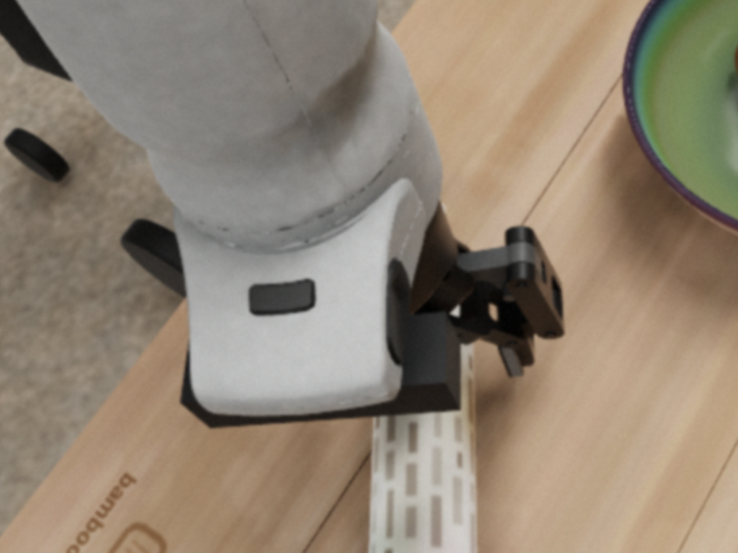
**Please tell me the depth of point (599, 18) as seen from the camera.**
Around 61.2 cm.

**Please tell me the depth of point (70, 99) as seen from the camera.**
Around 135.8 cm.

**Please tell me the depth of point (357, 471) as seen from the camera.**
Around 52.0 cm.

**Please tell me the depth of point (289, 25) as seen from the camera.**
Around 24.9 cm.

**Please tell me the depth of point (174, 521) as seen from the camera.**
Around 53.5 cm.

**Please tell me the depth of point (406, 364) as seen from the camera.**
Around 32.9 cm.

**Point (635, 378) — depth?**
Around 50.0 cm.

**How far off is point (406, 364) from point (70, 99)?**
Around 113.3 cm.

